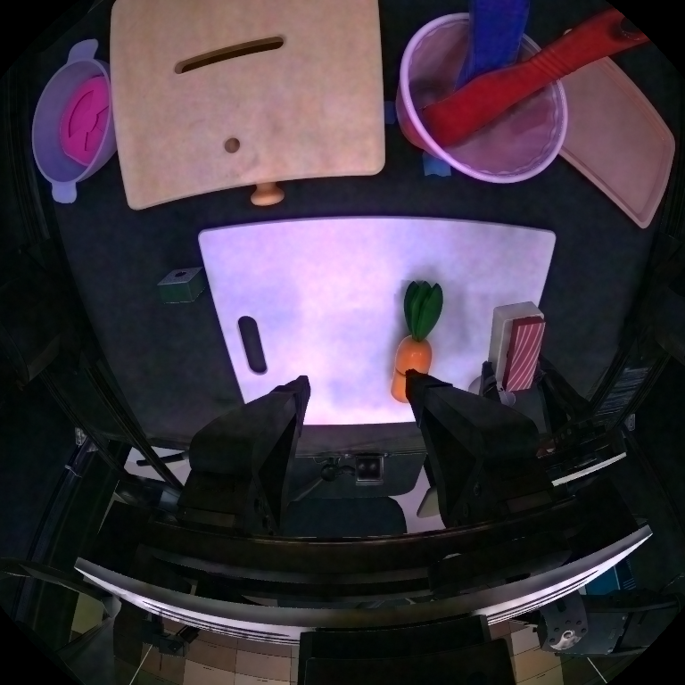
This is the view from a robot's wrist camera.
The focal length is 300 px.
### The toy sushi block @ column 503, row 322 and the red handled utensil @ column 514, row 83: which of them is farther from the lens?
The toy sushi block

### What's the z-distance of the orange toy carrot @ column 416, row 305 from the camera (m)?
0.269 m

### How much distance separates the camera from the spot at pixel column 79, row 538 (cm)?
38.3 cm

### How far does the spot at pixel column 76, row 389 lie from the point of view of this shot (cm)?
39.4 cm

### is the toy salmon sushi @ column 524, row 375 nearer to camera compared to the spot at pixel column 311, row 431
Yes

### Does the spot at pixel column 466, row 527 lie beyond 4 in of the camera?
No

